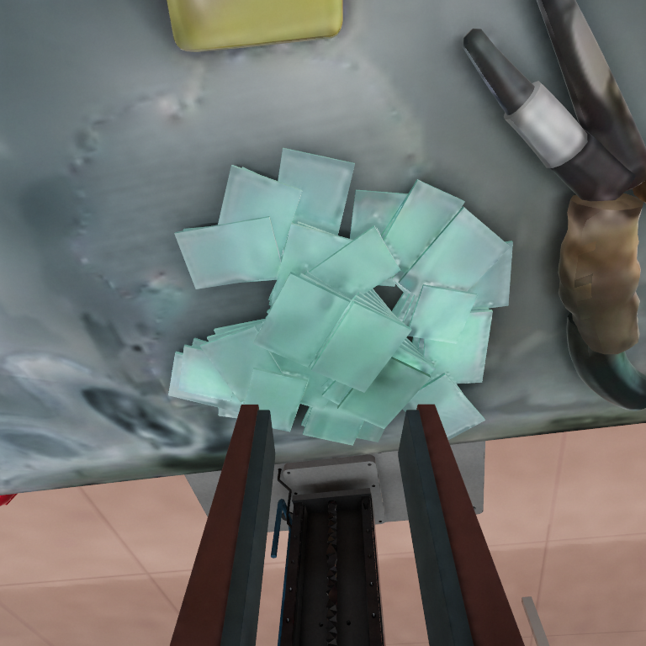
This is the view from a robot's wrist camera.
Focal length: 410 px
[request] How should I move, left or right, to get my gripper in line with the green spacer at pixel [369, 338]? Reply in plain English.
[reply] Relative to the end effector, the green spacer at pixel [369, 338] falls on the right.
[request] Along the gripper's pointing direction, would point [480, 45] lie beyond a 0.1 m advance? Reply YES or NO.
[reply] NO
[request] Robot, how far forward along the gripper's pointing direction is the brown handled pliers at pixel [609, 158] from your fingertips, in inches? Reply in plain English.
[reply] Counting only the direction the gripper points, the brown handled pliers at pixel [609, 158] is ahead of the jaw tips by 2.2 in.
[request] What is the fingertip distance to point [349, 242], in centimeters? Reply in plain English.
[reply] From the end effector fingertips to point [349, 242] it is 6.7 cm.
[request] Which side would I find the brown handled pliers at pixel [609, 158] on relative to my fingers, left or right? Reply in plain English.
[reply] Compared with the jaws, the brown handled pliers at pixel [609, 158] is off to the right.
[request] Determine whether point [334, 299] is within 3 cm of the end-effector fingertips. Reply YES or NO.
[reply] NO
